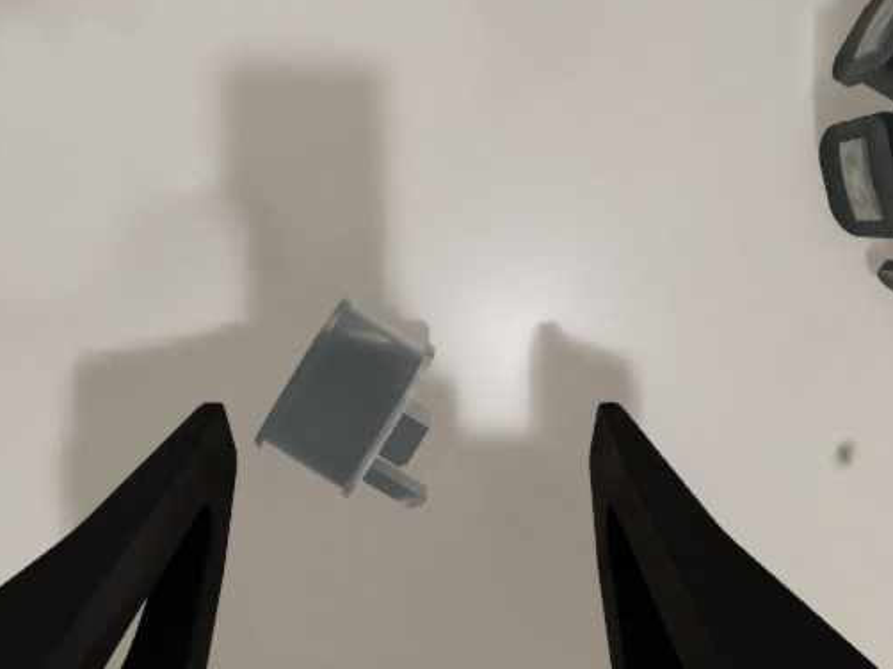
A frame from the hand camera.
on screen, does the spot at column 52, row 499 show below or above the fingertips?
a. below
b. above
a

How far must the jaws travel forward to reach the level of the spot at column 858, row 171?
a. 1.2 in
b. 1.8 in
b

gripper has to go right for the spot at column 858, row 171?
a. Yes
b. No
a

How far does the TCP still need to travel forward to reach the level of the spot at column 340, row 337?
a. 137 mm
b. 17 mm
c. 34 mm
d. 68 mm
b

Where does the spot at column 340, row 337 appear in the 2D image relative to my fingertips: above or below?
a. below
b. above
b

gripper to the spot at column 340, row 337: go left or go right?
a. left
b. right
a

